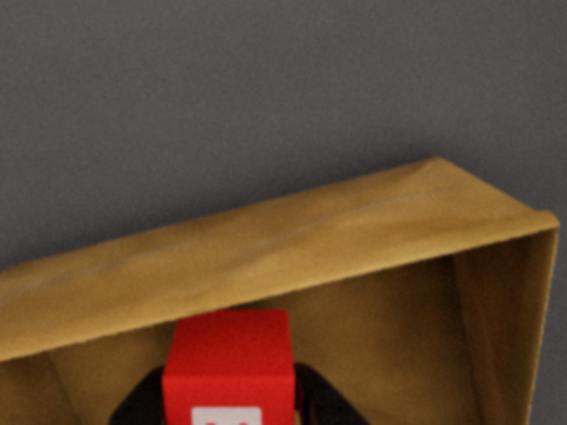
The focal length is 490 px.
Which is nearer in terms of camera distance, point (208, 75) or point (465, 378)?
point (208, 75)

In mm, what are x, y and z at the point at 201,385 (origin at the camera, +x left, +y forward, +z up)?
(19, 106, -38)

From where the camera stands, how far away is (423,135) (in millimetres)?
133

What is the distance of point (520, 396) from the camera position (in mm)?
98

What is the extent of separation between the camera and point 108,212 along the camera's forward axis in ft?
0.440

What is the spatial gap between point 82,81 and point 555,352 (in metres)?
0.158

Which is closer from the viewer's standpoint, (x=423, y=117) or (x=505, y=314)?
(x=505, y=314)

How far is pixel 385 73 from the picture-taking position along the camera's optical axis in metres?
0.127

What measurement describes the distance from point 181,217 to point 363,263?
0.068 metres

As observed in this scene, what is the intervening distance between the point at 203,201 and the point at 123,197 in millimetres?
23

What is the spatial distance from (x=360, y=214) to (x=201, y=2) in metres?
0.066

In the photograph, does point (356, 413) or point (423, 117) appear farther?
point (423, 117)

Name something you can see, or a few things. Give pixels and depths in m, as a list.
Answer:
- red cube (241, 396): 0.107 m

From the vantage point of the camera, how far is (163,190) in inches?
5.23

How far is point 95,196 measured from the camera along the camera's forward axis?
13.2cm

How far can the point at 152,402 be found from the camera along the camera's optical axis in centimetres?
10.9

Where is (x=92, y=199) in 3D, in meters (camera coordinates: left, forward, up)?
(0.054, 0.133, 0.004)

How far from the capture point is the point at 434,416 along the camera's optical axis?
16.0 cm
